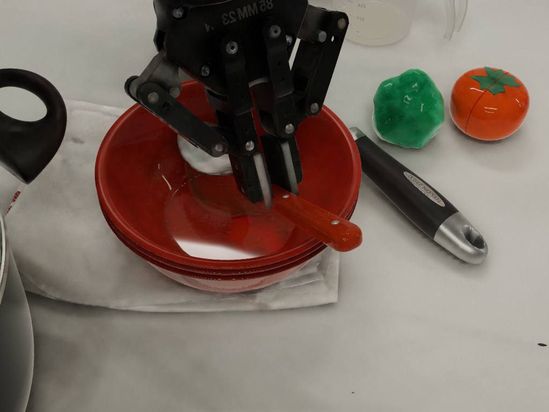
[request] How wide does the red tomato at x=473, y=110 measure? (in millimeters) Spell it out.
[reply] Fifty-eight millimetres
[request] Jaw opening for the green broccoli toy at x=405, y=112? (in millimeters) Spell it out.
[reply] Fifty-one millimetres
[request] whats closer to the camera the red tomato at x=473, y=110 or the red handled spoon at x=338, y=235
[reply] The red handled spoon
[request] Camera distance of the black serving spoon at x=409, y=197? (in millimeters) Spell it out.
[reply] Five hundred thirty-four millimetres
